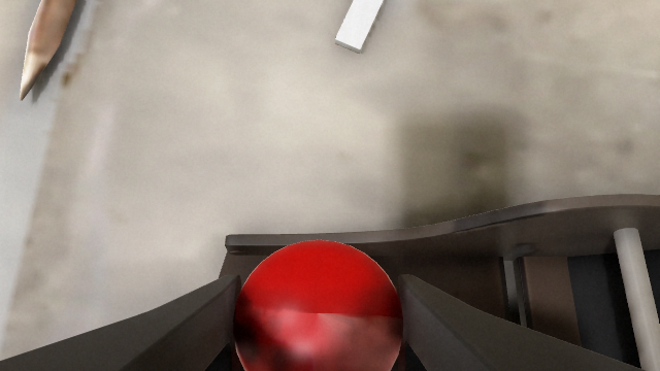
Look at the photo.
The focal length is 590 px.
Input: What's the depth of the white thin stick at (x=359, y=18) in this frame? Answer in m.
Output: 0.153
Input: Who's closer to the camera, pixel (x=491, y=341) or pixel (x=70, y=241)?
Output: pixel (x=491, y=341)
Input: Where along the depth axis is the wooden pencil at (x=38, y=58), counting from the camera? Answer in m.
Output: 0.148
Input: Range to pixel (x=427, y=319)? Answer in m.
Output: 0.084
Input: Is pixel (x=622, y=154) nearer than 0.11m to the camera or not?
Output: no
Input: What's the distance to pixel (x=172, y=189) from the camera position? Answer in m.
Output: 0.148
